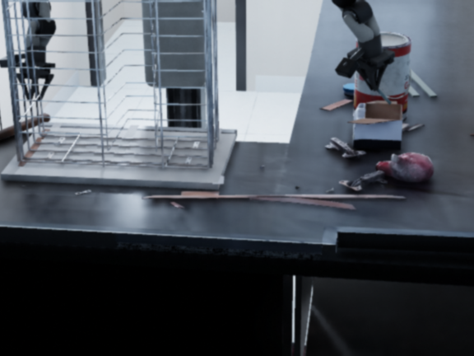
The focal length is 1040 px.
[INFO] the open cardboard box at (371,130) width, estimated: 0.12 m
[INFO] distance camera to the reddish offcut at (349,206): 2.33 m
